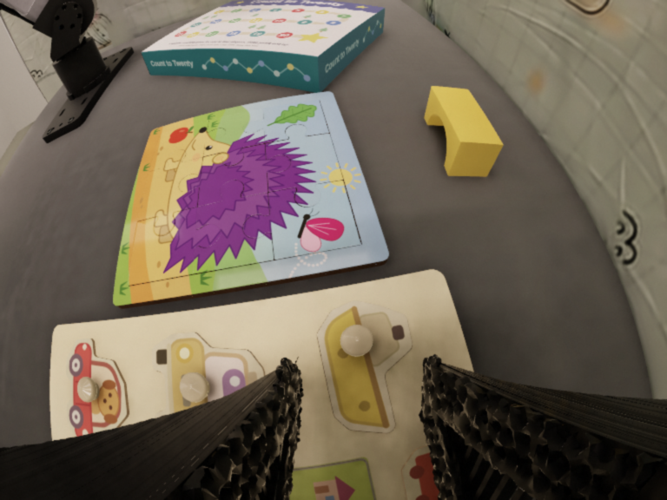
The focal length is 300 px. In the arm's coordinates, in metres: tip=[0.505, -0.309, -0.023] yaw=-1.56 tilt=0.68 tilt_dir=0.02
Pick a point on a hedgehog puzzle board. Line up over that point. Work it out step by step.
Hedgehog puzzle board: at (351, 169)
Going straight down, the gripper lands at: (355, 386)
Gap right in the picture ≈ 0.002 m
Gap up in the picture ≈ 0.111 m
Picture right, in the arm's axes = (cos(yaw), sin(yaw)) = (cos(-1.56), sin(-1.56)) = (0.011, -1.000)
Picture up, in the arm's axes = (-sin(yaw), cos(yaw)) = (1.000, 0.011)
Move = gap right × picture right + gap up × picture up = 0.002 × (0.011, -1.000) + 0.111 × (1.000, 0.011) = (0.111, -0.001) m
Goal = tip + move = (0.505, -0.309) + (0.111, -0.001) = (0.616, -0.310) m
Distance to move = √(0.111² + (-0.001)²) = 0.111 m
Lined up to begin with (within 0.02 m)? 0.111 ≥ 0.02, so no
